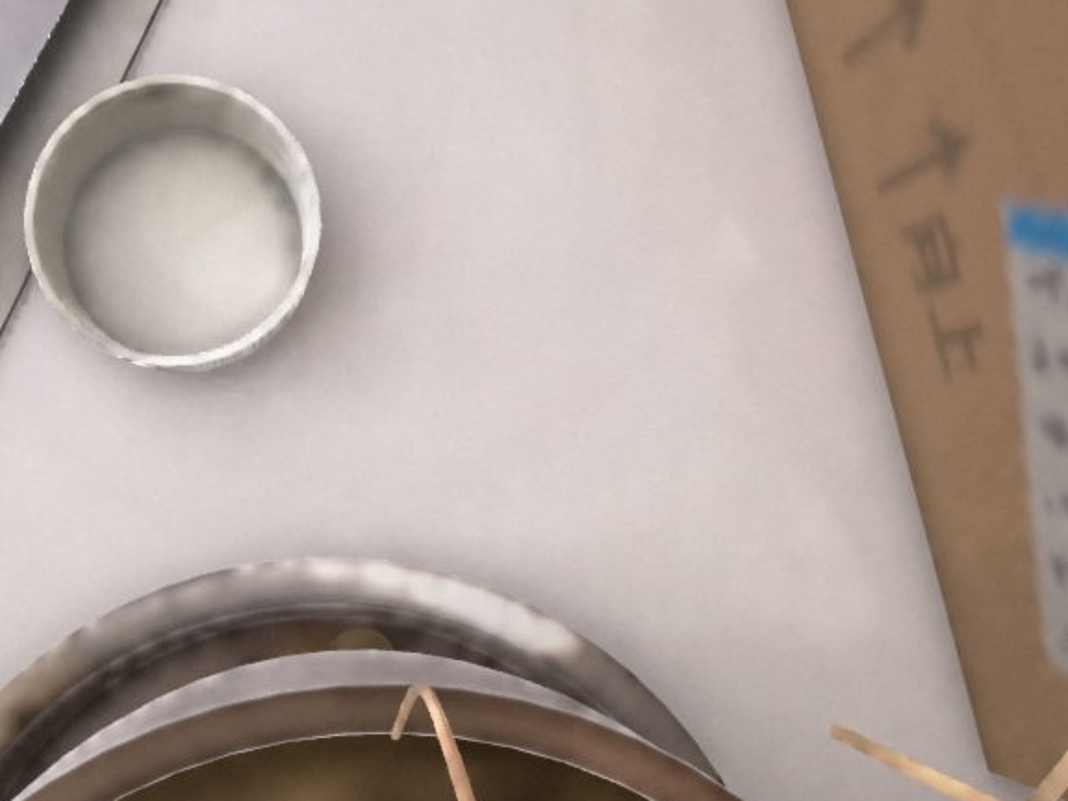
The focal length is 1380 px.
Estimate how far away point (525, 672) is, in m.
0.432
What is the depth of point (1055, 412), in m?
0.360
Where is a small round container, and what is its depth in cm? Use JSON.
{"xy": [191, 169], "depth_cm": 44.7}
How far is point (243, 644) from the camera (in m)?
0.438
